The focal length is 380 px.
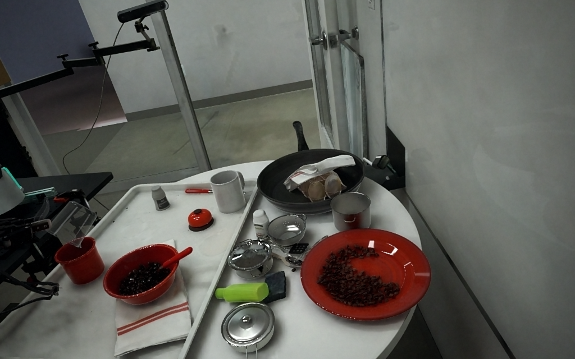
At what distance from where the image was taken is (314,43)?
66.69 inches

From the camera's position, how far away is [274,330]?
2.354 ft

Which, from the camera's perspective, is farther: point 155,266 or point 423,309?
point 423,309

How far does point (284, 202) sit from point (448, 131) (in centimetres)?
42.6

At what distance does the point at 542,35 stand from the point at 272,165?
787 millimetres

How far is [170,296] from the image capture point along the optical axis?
0.827 m

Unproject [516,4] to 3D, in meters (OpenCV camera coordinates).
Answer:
(0.337, -0.257, 0.564)

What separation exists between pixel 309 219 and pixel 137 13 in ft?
2.929

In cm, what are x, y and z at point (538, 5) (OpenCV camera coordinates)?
(34.0, -23.6, 51.9)

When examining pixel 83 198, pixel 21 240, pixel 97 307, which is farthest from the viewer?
pixel 83 198

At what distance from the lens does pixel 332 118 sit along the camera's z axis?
6.401 ft

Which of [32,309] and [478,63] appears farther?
[32,309]

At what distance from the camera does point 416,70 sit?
102.1 cm

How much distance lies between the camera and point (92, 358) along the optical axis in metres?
0.725

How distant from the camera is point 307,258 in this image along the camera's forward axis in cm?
83.8

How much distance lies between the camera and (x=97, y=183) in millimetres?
1258

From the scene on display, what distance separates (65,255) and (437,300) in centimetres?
106.8
